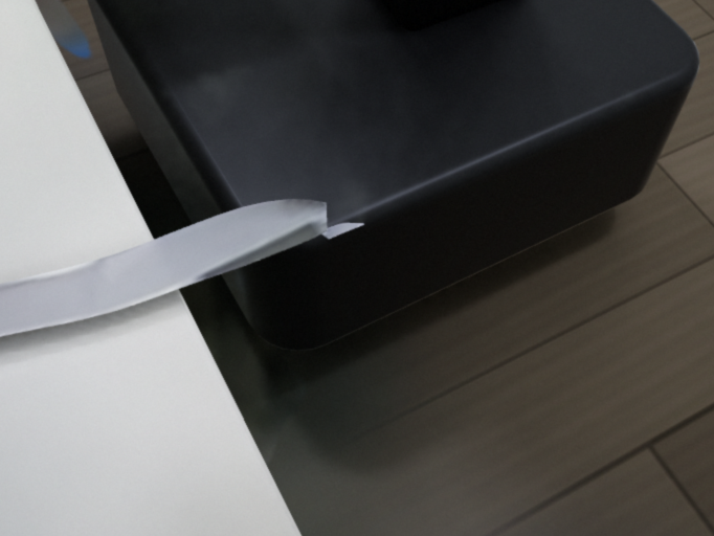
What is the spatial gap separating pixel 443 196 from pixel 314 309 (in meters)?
0.19

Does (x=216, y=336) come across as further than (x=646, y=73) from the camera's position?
Yes

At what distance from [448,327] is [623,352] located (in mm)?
243

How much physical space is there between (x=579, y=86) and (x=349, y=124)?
27.3 cm

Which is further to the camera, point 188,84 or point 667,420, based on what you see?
point 667,420

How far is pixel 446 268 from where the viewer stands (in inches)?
40.75

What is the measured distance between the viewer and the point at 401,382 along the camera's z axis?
1102mm

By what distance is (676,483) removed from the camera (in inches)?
40.18

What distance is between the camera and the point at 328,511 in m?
1.00

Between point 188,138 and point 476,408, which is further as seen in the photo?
point 476,408

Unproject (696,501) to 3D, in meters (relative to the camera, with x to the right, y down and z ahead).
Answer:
(0.424, 0.292, 1.007)

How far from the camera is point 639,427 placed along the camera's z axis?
1.06 meters

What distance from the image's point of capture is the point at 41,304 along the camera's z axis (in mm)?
226

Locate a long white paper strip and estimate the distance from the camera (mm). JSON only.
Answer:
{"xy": [282, 227], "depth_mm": 237}

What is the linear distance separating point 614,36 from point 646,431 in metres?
0.50

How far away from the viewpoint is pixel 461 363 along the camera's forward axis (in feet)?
3.66

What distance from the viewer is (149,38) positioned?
3.290 ft

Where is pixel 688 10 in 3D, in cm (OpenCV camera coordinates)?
(60.4, -46.9, 152.0)
